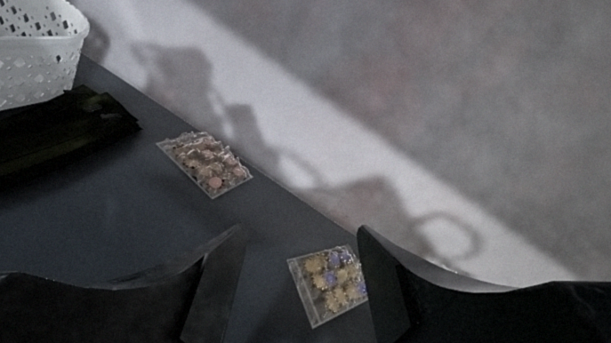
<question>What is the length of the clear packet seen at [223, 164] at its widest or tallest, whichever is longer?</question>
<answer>About 8.4 centimeters</answer>
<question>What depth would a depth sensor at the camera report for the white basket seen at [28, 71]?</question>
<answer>About 17.0 centimeters</answer>
